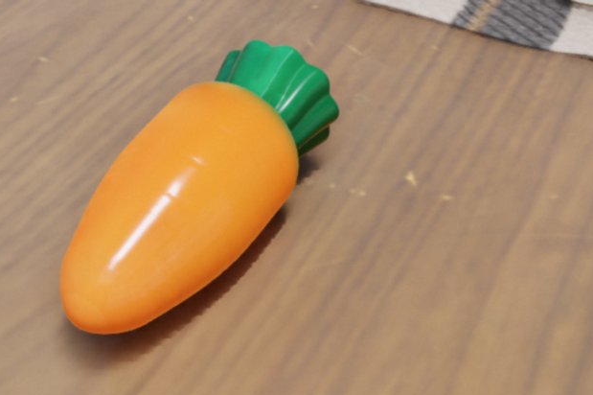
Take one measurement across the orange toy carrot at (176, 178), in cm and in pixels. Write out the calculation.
Actual size ~ 3.7 cm
Edges: (132, 141), (250, 242)
Size in pixels = sqrt((250 - 132)**2 + (242 - 141)**2) = 155 px
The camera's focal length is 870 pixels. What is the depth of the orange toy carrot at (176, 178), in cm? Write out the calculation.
Depth = focal length * actual size / size in pixels = 870 * 3.7 / 155 = 20.8 cm
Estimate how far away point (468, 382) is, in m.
0.202
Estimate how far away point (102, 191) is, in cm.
19.6
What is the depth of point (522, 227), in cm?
23.9
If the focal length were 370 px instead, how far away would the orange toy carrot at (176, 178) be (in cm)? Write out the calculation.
Depth = focal length * actual size / size in pixels = 370 * 3.7 / 155 = 8.8 cm
